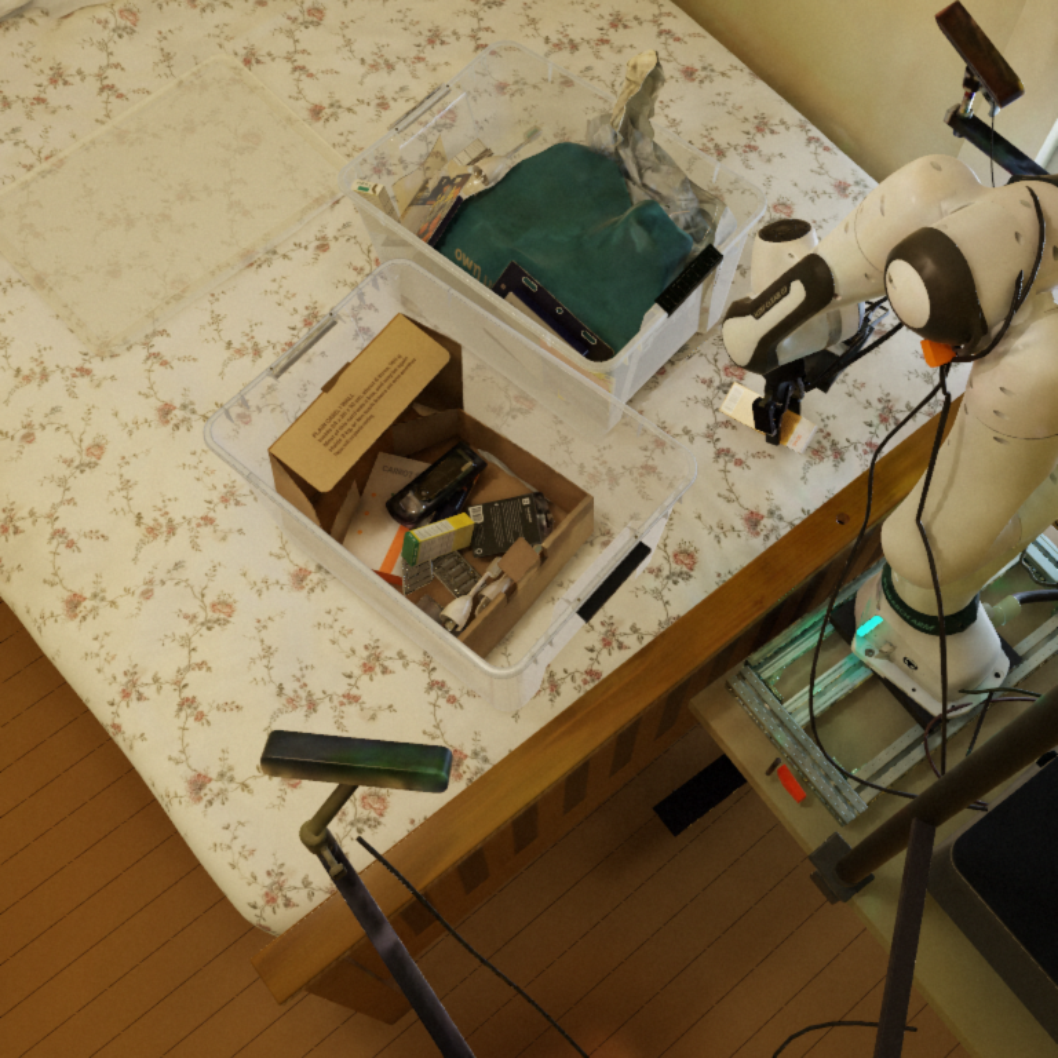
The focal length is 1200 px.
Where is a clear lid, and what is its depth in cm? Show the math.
Pixel: (121, 205)
Endpoints: (34, 288), (293, 111)
Size in the image = sqrt((293 - 34)^2 + (288 - 111)^2) = 314 px
Real size ≈ 54.2 cm
Distance = focal length * real size / size in the image = 1200 * 54.2 / 314 = 207.1 cm
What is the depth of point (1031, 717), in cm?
91.7
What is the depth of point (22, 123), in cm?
209.5
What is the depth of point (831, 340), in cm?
151.2
